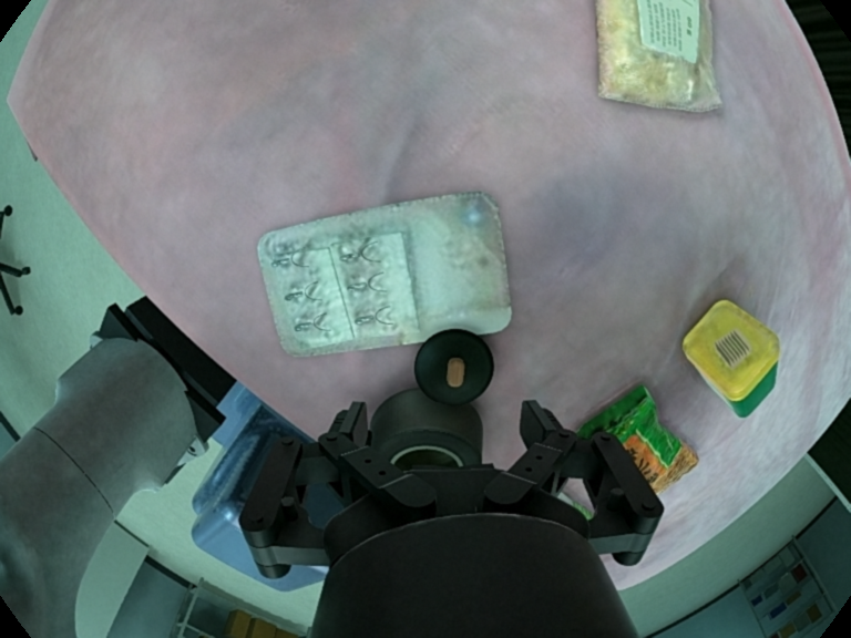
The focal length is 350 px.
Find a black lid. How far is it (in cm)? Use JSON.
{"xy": [452, 362], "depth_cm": 24.3}
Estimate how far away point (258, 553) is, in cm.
8.2
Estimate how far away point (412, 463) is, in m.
0.313
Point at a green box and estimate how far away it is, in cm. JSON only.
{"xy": [766, 389], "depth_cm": 20.5}
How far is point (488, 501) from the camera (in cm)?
9.2
